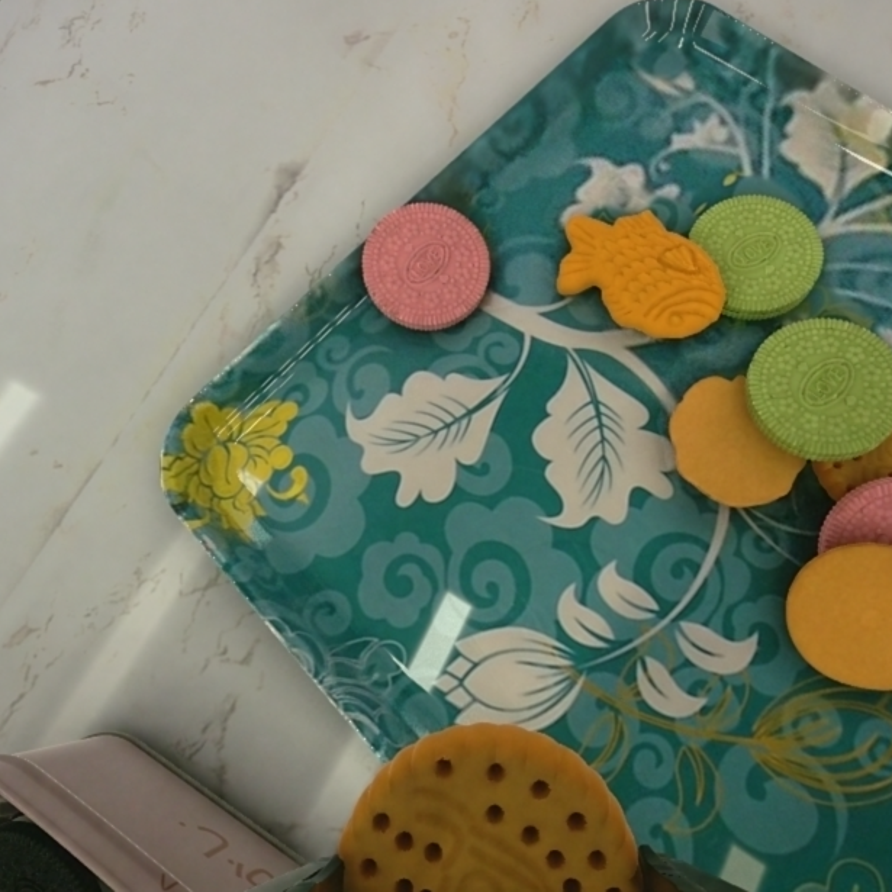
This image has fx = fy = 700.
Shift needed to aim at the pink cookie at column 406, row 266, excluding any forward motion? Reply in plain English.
That's 2.9cm left and 7.6cm up.
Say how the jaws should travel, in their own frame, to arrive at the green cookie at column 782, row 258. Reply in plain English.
Head 9.8cm right, 7.9cm up and 15.5cm forward.
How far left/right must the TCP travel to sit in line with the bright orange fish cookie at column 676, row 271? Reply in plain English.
From here, 6.0cm right.
